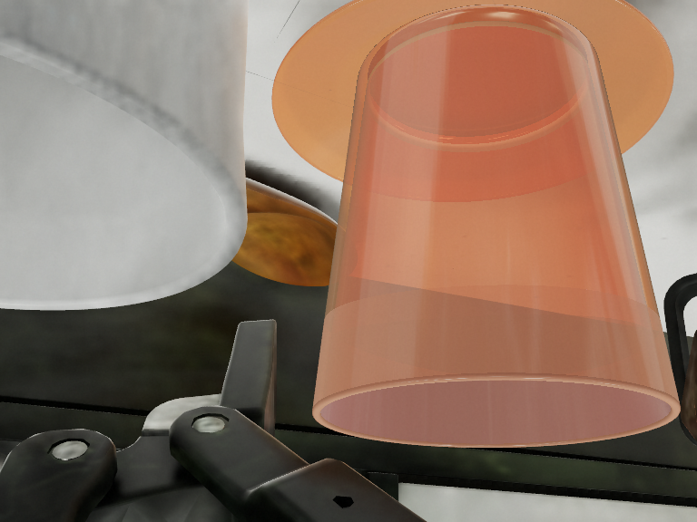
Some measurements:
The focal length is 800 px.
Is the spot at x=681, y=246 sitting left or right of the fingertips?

right

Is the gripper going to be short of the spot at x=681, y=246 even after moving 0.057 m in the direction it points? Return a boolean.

true

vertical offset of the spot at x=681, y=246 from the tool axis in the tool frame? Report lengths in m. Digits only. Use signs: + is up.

-0.021

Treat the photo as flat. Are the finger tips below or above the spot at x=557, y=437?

above

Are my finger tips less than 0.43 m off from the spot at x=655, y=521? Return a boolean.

true

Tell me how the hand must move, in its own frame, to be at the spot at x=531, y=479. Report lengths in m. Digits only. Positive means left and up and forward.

[-0.049, -0.116, 0.113]

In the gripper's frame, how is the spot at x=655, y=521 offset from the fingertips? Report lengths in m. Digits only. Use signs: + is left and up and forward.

[-0.103, -0.140, 0.117]

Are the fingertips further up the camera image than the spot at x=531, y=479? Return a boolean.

true

